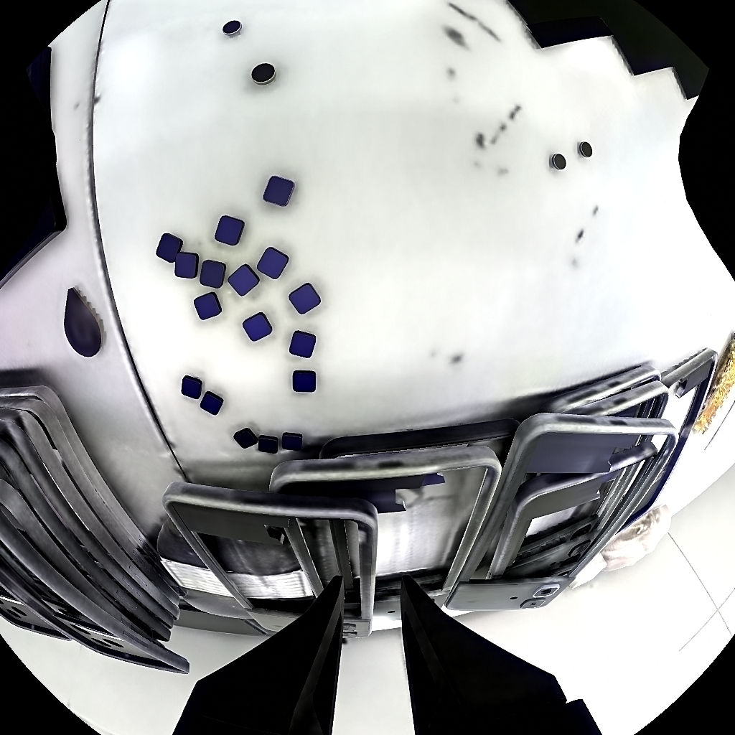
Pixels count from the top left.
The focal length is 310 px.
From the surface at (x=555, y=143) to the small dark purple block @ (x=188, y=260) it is 116 mm.
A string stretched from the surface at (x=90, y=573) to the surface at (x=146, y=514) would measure 48 mm.
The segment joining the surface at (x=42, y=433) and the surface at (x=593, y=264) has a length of 215 mm.
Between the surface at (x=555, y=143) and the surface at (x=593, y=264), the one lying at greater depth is the surface at (x=593, y=264).
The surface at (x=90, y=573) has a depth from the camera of 80 mm.
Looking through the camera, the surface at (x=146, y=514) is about 124 mm away.
